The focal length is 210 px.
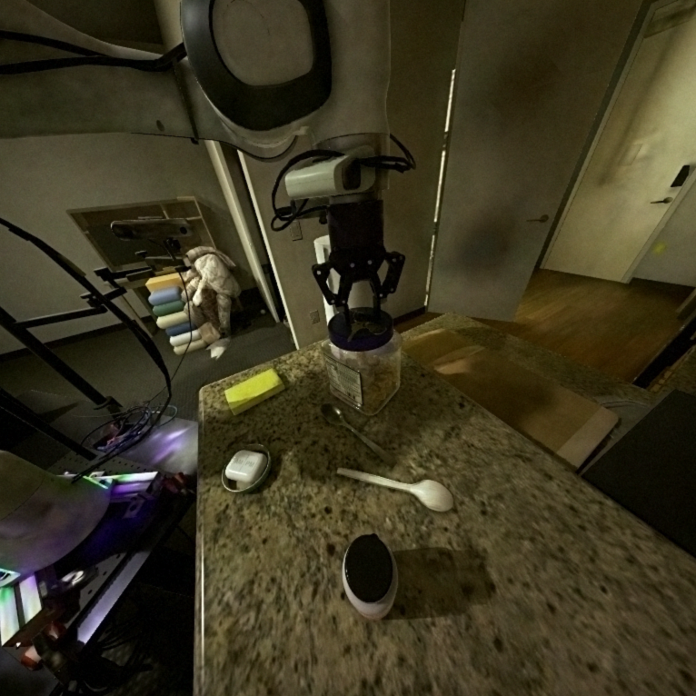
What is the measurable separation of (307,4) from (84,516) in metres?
0.847

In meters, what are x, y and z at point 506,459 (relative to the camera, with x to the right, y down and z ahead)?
(0.246, 0.173, 0.331)

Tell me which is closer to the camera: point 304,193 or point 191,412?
point 304,193

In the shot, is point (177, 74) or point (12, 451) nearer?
point (177, 74)

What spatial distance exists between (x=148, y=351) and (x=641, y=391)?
3.523 ft

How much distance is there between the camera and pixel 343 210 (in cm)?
25.0

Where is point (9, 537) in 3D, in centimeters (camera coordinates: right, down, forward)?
(-58.6, 32.9, 37.0)

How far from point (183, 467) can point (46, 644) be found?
0.980 feet

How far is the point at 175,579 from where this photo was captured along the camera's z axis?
599mm

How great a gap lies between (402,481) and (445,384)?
0.746 ft

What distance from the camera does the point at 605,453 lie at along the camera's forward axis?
1.057 ft

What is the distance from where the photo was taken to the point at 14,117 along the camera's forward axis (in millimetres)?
170

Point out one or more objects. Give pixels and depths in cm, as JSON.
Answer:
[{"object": "kitchen sponge", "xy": [243, 401], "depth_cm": 45.3}, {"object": "white plastic spoon", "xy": [422, 491], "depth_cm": 29.6}, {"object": "clear plastic jar", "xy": [350, 376], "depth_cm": 37.7}]

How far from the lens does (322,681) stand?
195mm

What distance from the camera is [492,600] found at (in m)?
0.223

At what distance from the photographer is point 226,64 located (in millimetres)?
160

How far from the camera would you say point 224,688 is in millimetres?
197

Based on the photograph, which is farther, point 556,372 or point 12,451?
point 12,451
